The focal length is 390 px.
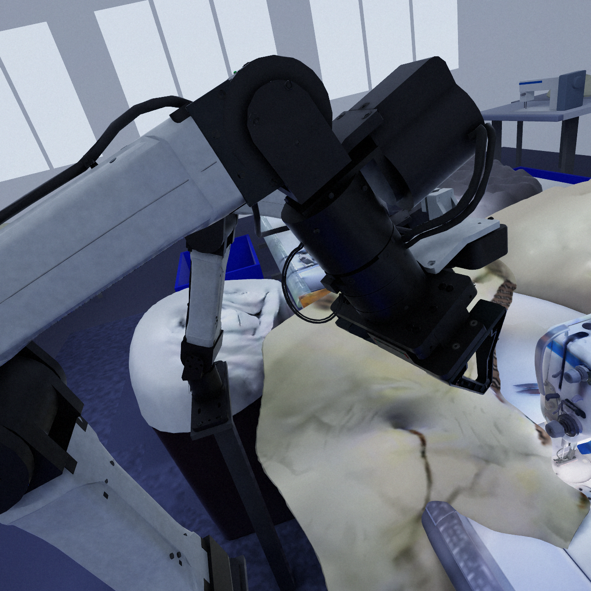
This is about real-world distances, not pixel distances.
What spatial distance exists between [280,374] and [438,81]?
711 mm

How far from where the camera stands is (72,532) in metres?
0.270

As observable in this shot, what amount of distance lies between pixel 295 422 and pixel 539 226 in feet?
2.453

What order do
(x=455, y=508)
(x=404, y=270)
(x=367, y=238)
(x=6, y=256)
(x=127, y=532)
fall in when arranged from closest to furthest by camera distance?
(x=6, y=256) → (x=367, y=238) → (x=404, y=270) → (x=127, y=532) → (x=455, y=508)

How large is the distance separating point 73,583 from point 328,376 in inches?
50.19

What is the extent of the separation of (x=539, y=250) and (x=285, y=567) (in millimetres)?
1070

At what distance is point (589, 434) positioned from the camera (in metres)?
0.434

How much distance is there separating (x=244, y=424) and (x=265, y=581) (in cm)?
51.8

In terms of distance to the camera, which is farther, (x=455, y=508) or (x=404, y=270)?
(x=455, y=508)

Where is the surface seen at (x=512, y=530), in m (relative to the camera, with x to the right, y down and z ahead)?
(0.263, 0.284, 0.474)

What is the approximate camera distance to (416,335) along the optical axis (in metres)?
0.260

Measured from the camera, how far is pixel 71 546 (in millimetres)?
276

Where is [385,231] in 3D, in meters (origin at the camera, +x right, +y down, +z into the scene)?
(0.057, -0.041, 0.247)

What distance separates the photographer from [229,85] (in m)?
0.183

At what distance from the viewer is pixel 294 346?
0.879 meters

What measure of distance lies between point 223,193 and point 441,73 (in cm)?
14.2

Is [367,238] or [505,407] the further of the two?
[505,407]

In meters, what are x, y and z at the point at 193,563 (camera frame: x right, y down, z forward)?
(-0.088, 0.231, 0.337)

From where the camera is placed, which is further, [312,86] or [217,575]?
[217,575]

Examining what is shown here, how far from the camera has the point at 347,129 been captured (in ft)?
0.732

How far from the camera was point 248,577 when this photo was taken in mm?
1209

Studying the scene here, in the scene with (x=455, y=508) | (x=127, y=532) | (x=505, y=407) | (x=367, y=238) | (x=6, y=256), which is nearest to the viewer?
(x=6, y=256)

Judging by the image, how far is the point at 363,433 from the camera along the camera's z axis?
0.636 m
